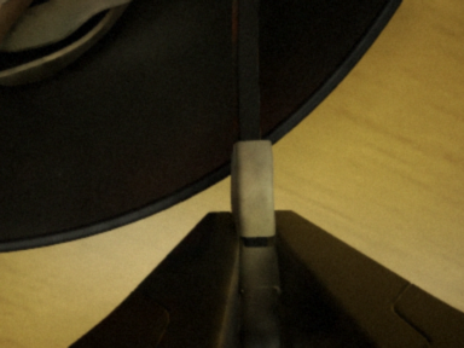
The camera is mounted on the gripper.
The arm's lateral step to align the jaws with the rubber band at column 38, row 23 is 4.3 centimetres left.
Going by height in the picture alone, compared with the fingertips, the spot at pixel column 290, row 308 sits lower.
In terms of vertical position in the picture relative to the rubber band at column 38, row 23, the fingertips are further down.
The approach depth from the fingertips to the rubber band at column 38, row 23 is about 6.0 centimetres.
